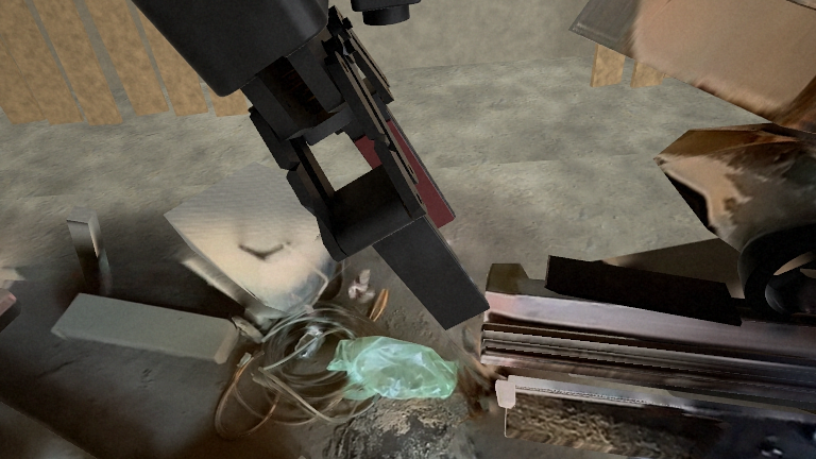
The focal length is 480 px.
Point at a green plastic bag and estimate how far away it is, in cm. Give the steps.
Location: (409, 378)
Endpoints: (352, 366), (450, 368)
Span in the image = sqrt((450 - 352)^2 + (368 - 366)^2) = 98 px
Real span: about 29.9 cm
Distance from the camera = focal length * real span / span in the image = 480 * 29.9 / 98 = 146.4 cm
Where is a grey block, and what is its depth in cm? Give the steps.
Location: (105, 315)
Endpoints: (64, 311), (231, 344)
Span in the image = sqrt((231 - 64)^2 + (344 - 311)^2) = 170 px
Real span: about 58.7 cm
Distance from the camera = focal length * real span / span in the image = 480 * 58.7 / 170 = 165.7 cm
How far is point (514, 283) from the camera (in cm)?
35.1
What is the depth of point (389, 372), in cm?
143.3
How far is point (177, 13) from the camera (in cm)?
12.4
